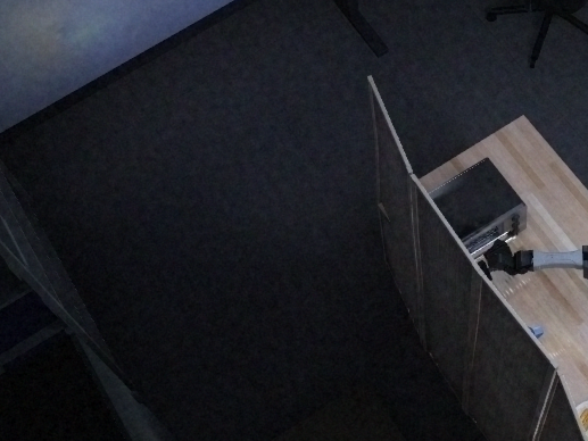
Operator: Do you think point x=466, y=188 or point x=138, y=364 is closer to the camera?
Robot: Should be point x=466, y=188.
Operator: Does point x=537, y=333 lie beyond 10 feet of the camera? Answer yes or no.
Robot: Yes.
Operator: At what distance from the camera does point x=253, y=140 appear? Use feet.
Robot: Depth: 19.0 feet.
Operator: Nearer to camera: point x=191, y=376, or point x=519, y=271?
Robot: Point x=519, y=271 is the nearer one.
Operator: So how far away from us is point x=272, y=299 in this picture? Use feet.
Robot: I'd say 17.7 feet.
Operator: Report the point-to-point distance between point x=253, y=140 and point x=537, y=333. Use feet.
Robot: 6.9 feet or so.
